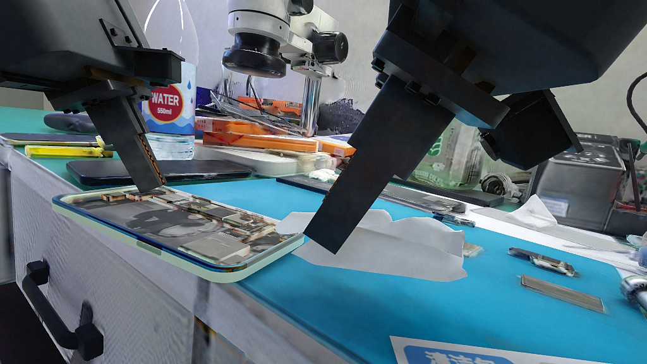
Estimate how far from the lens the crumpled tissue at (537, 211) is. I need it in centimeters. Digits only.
33.4
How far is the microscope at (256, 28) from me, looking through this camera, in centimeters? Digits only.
41.4
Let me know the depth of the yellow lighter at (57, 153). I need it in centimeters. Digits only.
33.6
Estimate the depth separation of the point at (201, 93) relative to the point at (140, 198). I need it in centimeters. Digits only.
65.0
